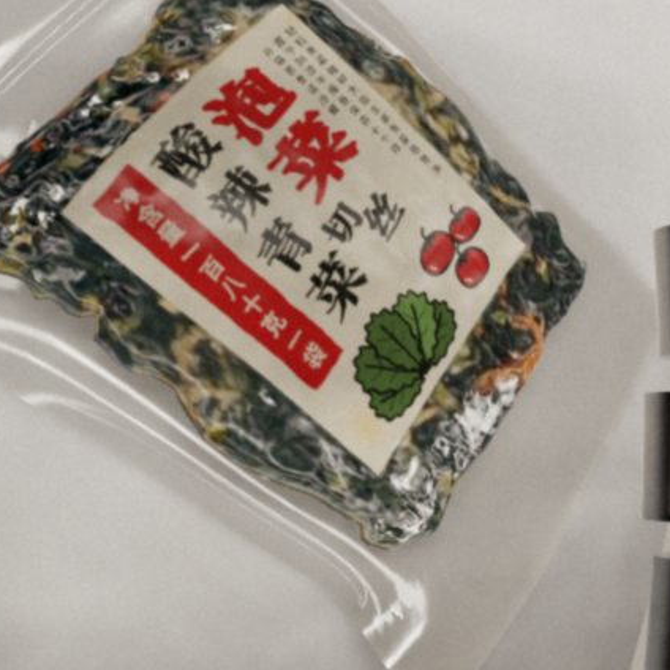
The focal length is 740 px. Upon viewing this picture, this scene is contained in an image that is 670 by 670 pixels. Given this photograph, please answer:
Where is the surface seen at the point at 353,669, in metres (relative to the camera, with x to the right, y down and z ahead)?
(0.004, 0.107, 0.222)

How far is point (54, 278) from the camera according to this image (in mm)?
189

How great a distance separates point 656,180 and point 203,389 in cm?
22.9

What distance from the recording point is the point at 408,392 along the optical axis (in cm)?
22.6

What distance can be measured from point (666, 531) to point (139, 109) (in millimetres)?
262

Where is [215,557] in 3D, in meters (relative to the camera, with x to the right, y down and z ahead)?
(-0.036, 0.064, 0.210)

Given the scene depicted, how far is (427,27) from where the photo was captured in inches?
10.58

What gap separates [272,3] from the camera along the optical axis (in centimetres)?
22.7

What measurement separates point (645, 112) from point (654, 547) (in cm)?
19.9

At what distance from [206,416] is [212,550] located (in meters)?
0.04

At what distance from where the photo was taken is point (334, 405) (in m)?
0.21

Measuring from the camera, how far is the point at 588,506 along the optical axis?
0.890ft

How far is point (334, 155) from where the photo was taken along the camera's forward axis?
0.23m

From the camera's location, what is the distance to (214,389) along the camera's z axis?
7.90 inches

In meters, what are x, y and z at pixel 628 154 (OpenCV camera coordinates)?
(0.126, -0.085, 0.306)

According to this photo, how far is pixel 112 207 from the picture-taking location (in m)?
0.20
